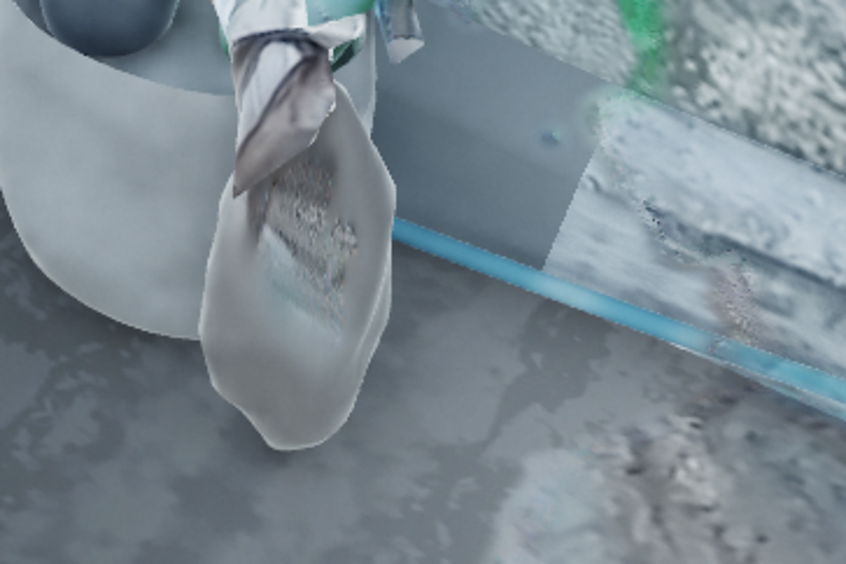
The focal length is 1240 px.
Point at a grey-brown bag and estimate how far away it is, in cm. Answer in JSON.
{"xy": [318, 164], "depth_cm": 64.8}
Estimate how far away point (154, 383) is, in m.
0.945
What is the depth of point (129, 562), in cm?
85.6
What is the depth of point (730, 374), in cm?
101.0
